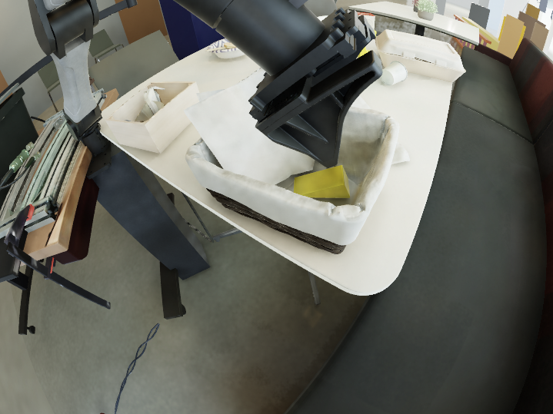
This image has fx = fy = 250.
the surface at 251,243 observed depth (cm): 108.6
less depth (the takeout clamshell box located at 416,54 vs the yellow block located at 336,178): yellow block
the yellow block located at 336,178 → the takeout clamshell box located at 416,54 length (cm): 43.1
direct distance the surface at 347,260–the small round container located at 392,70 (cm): 40.4
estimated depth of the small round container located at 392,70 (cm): 40.9
